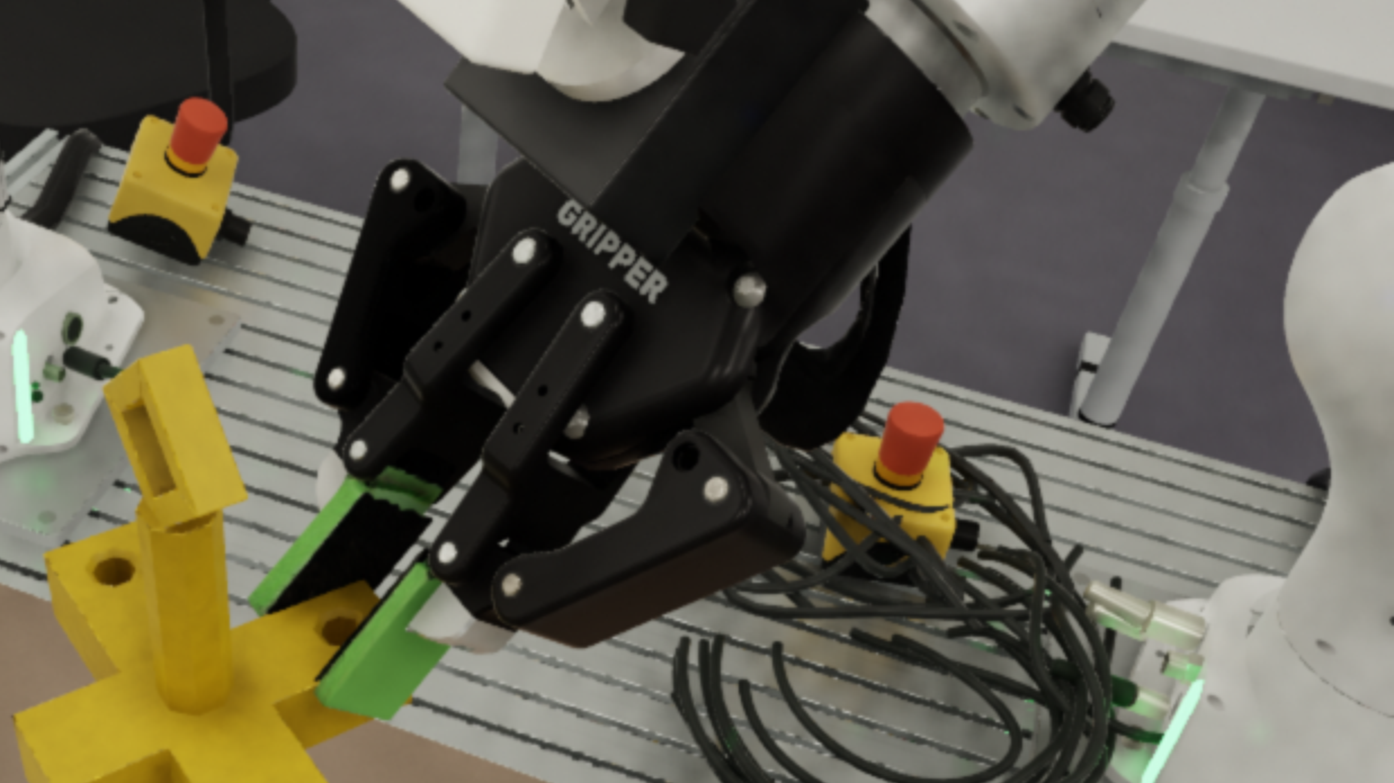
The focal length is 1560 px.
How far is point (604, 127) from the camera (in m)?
0.275
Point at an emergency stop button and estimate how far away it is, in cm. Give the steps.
Pixel: (176, 160)
Opposite edges: (168, 256), (218, 106)
Span in pixels = sqrt((218 - 168)^2 + (256 - 106)^2) = 158 px
Actual span: about 11.3 cm
Depth = focal length * actual span / span in pixels = 1560 * 11.3 / 158 = 111.6 cm
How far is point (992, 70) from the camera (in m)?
0.289
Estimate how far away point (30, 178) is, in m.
1.195
